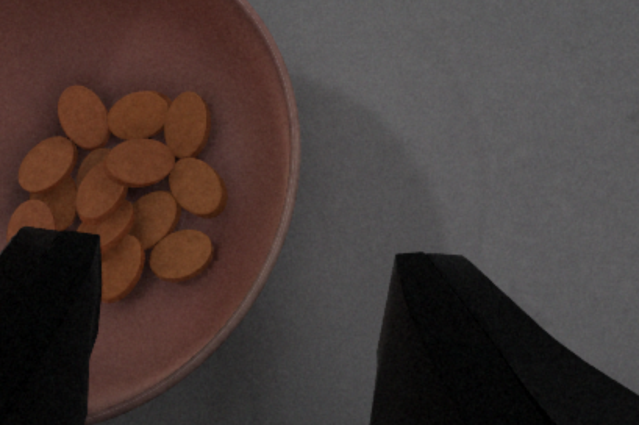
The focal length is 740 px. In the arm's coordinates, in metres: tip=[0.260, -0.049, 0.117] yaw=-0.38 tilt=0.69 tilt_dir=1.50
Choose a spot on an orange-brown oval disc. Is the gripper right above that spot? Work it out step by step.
Orange-brown oval disc: pixel (61, 197)
Spot straight below the gripper: (321, 324)
Error right in the image ≈ -0.087 m
Error up in the image ≈ 0.033 m
Image right, in the arm's axes = (cos(yaw), sin(yaw)) = (cos(-0.38), sin(-0.38)) = (0.929, -0.371)
Image up, in the arm's axes = (-sin(yaw), cos(yaw)) = (0.371, 0.929)
Move = error right × image right + error up × image up = -0.087 × (0.929, -0.371) + 0.033 × (0.371, 0.929) = (-0.069, 0.063) m
Target = tip + move = (0.260, -0.049) + (-0.069, 0.063) = (0.191, 0.014) m
Distance to move = √((-0.069)² + 0.063²) = 0.093 m
Lined up (within 0.02 m)? 0.093 ≥ 0.02, so no
